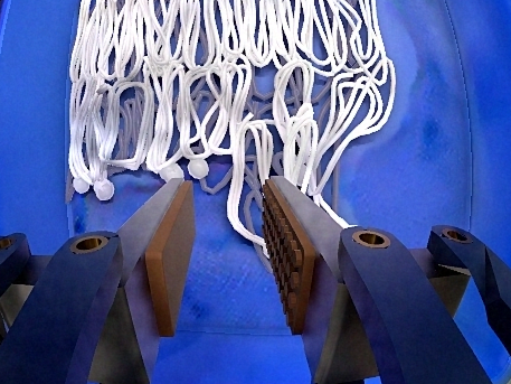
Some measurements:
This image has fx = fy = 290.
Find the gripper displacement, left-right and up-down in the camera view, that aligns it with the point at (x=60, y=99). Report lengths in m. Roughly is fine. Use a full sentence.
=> The sideways and vertical offset from the gripper's axis to the point at (x=60, y=99) is 0.15 m to the left and 0.05 m up.
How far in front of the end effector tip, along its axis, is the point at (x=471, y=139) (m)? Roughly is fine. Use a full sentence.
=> Along the gripper's pointing direction, the point at (x=471, y=139) lies ahead of the fingertips by 0.10 m.
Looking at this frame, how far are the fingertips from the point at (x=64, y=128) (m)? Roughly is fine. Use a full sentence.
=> The gap between the jaw tips and the point at (x=64, y=128) is about 0.21 m.
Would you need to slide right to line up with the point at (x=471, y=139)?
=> yes
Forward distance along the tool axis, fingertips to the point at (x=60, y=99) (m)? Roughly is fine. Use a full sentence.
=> Moving straight along its axis, the tool tip reaches the level of the point at (x=60, y=99) after 0.15 m.
